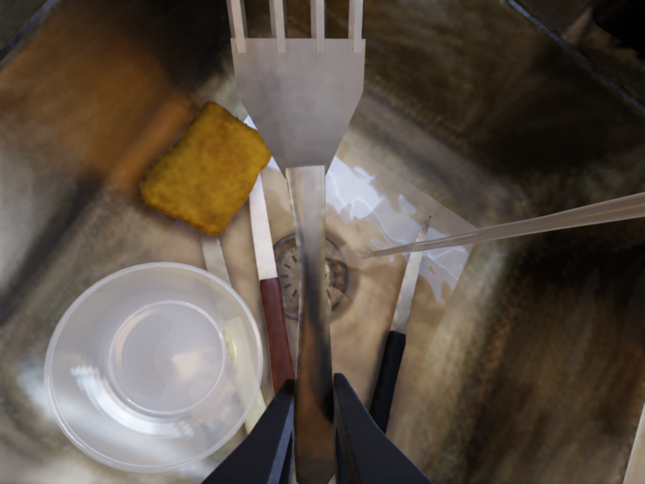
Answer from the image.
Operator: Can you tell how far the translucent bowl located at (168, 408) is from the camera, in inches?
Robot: around 8.5 inches
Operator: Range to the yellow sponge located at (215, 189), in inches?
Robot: around 8.4 inches
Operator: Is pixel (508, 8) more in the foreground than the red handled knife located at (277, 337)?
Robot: yes
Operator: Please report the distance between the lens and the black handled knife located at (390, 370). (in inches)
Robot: around 9.8 inches
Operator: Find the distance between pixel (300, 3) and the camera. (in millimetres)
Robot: around 229 millimetres
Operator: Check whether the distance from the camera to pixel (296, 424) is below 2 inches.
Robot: no
